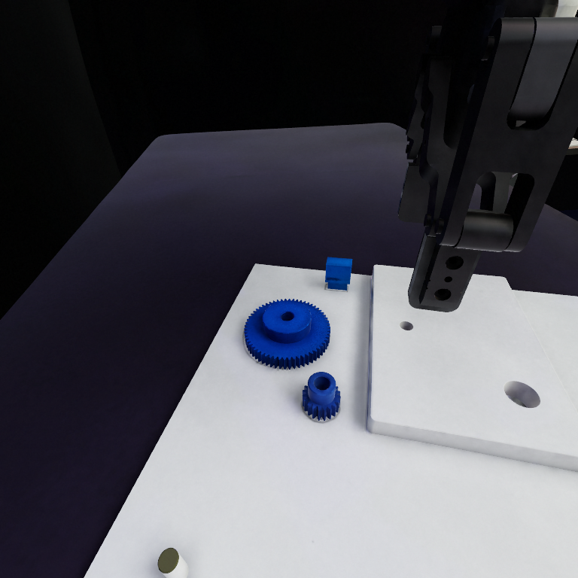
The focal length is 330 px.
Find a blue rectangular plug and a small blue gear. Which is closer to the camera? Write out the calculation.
Blue rectangular plug: at (337, 272), depth ≈ 26.9 cm
Small blue gear: at (320, 383), depth ≈ 18.9 cm
Compare the depths: 18.9 < 26.9
Closer: small blue gear
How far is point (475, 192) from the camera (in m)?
0.465
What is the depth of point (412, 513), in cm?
14.8
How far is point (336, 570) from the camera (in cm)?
13.3
